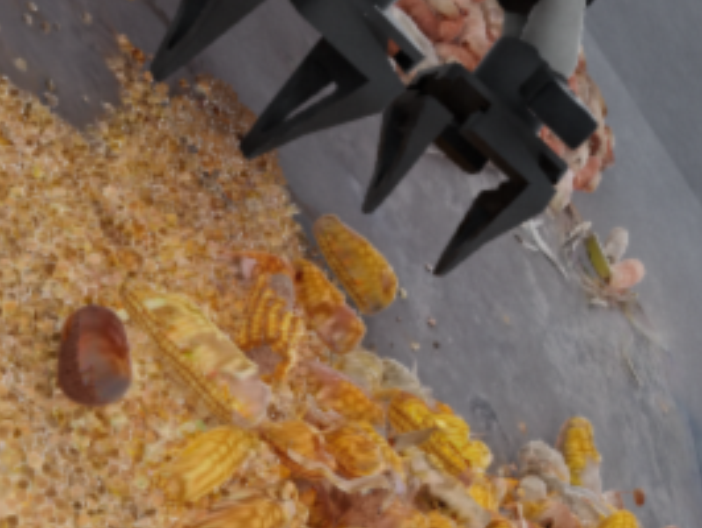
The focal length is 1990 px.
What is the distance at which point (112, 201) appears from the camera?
124.3 cm

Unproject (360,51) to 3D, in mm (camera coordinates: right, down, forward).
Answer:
(5, -103, 974)

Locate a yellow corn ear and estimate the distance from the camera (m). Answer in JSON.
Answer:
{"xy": [220, 373], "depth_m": 1.132}

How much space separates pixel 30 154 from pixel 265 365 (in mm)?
184

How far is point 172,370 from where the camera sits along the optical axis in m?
1.146

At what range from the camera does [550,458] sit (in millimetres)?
1550

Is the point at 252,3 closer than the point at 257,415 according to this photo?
Yes

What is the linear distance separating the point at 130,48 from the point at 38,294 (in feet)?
1.110

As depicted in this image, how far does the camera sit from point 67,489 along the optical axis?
3.220 ft

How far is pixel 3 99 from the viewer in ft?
3.963

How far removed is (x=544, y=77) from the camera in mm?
1175

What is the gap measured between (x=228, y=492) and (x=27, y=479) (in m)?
0.173

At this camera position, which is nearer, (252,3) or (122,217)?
(252,3)

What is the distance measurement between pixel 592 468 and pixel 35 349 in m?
0.662

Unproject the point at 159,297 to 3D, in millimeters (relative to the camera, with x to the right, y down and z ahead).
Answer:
(-109, 19, 1144)

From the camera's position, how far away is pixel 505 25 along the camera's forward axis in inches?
50.96

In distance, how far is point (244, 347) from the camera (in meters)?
1.192

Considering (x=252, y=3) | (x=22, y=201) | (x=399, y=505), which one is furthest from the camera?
(x=399, y=505)
